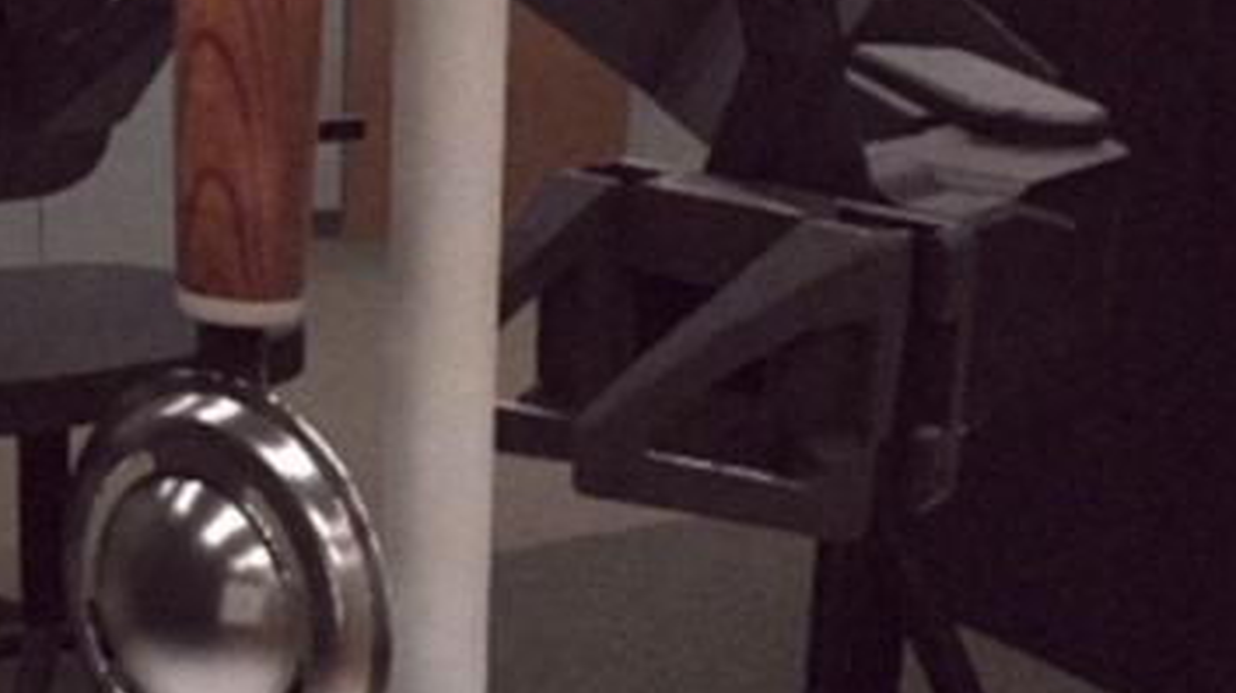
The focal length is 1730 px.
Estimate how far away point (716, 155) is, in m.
0.410
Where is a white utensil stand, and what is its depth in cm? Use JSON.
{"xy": [463, 131], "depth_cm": 29.1}
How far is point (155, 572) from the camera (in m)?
0.264
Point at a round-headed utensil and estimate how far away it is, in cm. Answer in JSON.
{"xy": [204, 596], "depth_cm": 26.2}
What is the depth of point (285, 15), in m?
0.251
